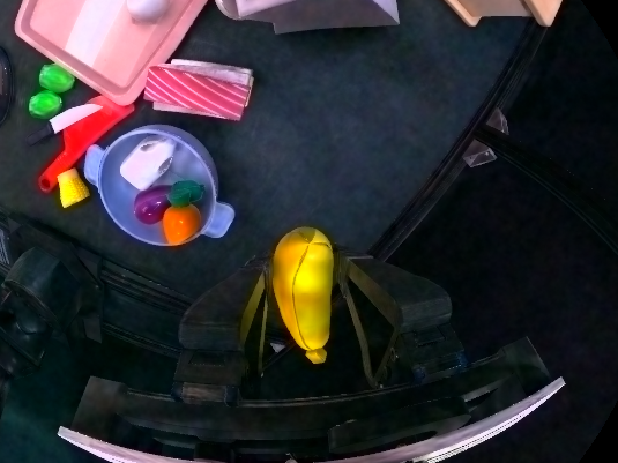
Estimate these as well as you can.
Input: How far must the fingertips go to be at the red toy utensil at column 84, row 128?
a: 2107 millimetres
b: 267 millimetres
c: 532 millimetres
d: 1059 millimetres
Output: b
Input: Please report the left/right offset of the pink rectangular tray at column 97, row 24 from the gripper.
a: 190 millimetres to the right
b: 190 millimetres to the left
Output: b
Input: How big is the sideways gap from the hand to the dark round lid at column 2, row 116, and which way?
a: 370 millimetres to the right
b: 370 millimetres to the left
Output: b
Input: Determine if the end effector, advanced 50 millimetres along its pointing direction, would still be short of the dark round lid at column 2, row 116.
a: No
b: Yes
Output: b
Input: please estimate depth for the pink rectangular tray at column 97, row 24
a: 375 millimetres
b: 243 millimetres
c: 102 millimetres
d: 158 millimetres
Output: d
